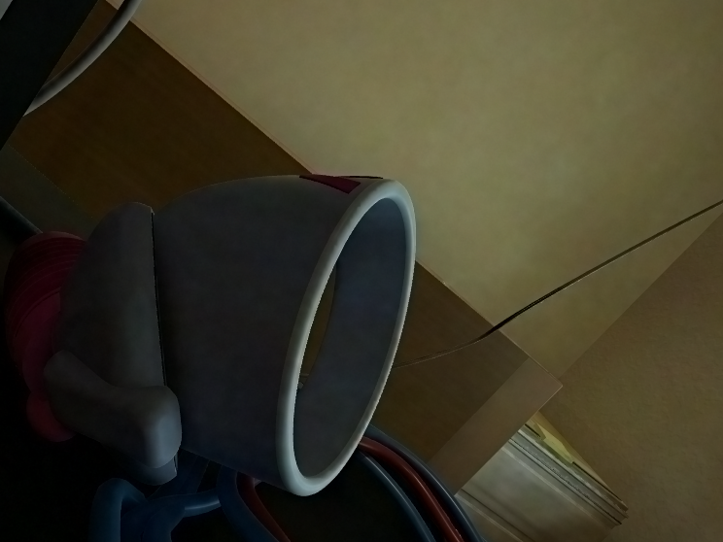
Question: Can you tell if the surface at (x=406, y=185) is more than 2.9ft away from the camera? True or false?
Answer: true

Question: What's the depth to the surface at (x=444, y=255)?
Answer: Estimated at 5.1ft.

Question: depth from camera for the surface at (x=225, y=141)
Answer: 2.2ft from the camera.

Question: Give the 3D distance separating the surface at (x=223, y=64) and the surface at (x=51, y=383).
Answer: Close to 4.6ft.

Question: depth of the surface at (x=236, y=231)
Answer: Estimated at 0.3ft.

